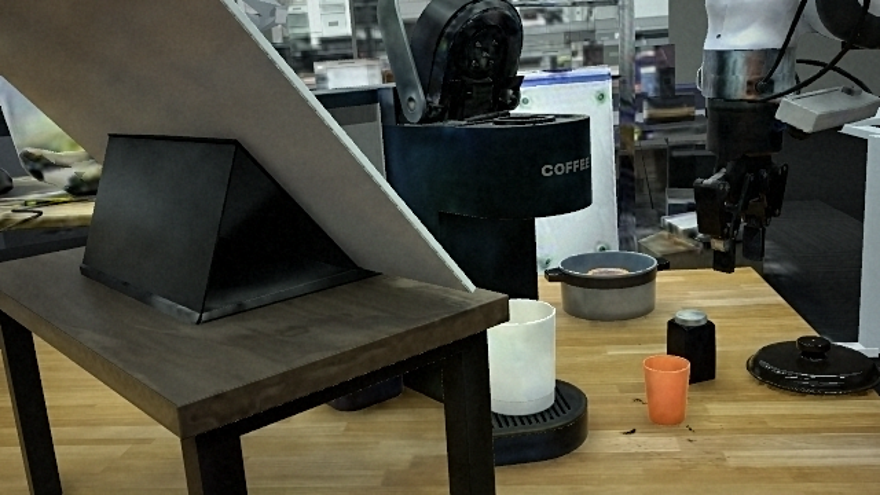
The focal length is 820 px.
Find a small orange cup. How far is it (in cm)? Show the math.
Pixel: (663, 400)
Opposite edges: (666, 354), (666, 424)
Size in pixels = 424 - 354 = 70 px
Real size ≈ 6.4 cm
Distance from the camera = focal length * real size / size in pixels = 820 * 6.4 / 70 = 75.0 cm
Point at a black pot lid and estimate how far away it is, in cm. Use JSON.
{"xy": [825, 370], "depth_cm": 77.6}
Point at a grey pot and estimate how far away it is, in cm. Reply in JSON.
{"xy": [586, 290], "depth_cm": 101.0}
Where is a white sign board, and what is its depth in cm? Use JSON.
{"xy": [252, 223], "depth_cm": 56.8}
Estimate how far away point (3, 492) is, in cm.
69.1
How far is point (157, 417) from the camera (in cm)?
36.3
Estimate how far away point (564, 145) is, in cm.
67.6
